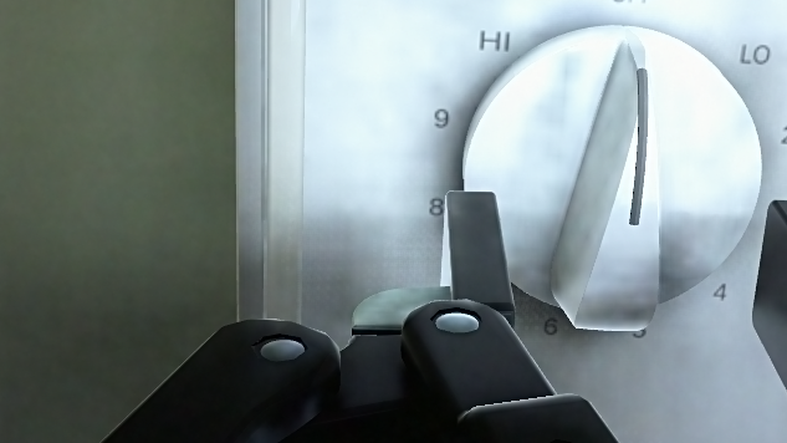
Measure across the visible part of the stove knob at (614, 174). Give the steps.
Physical size ≈ 5.0 cm
Endpoints: (519, 58), (701, 281)
Apparent size = sqrt((701 - 519)^2 + (281 - 58)^2) = 288 px
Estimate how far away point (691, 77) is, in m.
0.183
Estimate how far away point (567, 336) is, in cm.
20.8
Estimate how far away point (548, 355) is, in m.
0.209
